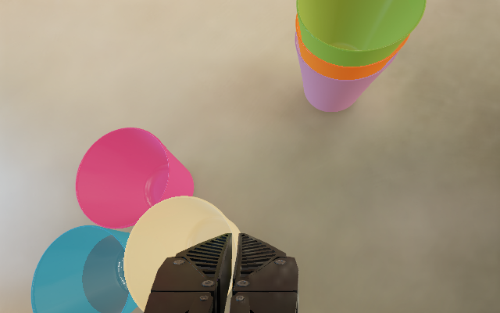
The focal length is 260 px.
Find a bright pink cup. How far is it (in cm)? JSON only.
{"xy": [136, 164], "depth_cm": 25.6}
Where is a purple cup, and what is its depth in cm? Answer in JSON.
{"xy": [314, 88], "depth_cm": 22.3}
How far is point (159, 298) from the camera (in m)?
0.091
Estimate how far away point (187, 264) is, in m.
0.121
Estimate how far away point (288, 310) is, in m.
0.084
